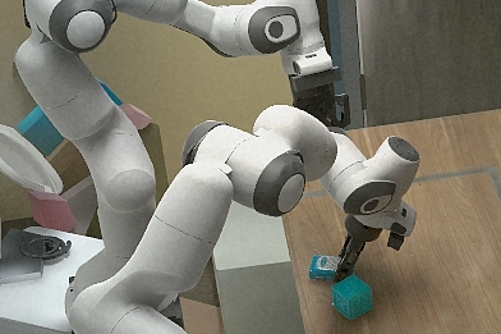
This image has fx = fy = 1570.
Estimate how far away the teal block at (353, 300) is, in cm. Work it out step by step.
Physical size ≈ 7.3 cm
Endpoints: (342, 280), (361, 313)
Size in the image = √((361 − 342)² + (313 − 280)²) = 38 px
Depth = focal length × physical size / size in the image = 1570 × 7.3 / 38 = 301.6 cm
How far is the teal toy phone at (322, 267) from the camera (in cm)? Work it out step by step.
Physical size ≈ 5.3 cm
Endpoints: (319, 279), (327, 255)
Size in the image = √((327 − 319)² + (279 − 255)²) = 25 px
Depth = focal length × physical size / size in the image = 1570 × 5.3 / 25 = 332.8 cm
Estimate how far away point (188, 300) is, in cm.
442.1
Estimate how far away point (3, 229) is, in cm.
476.4
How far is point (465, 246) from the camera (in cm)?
317.3
